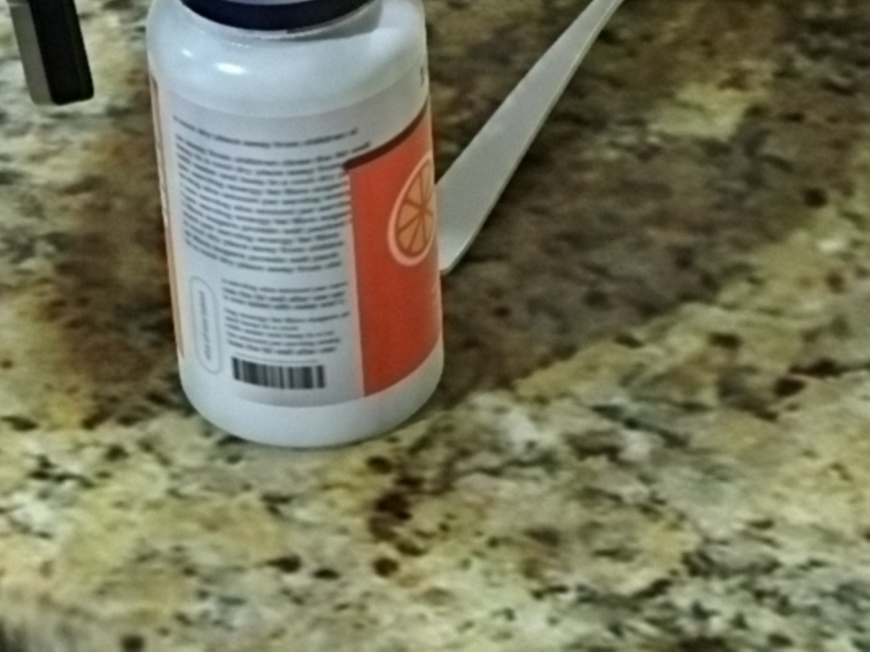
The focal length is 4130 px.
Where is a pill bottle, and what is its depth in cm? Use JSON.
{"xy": [321, 285], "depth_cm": 74.9}
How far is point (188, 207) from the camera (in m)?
0.752
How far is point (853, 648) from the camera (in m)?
0.711
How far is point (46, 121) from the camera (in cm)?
87.0
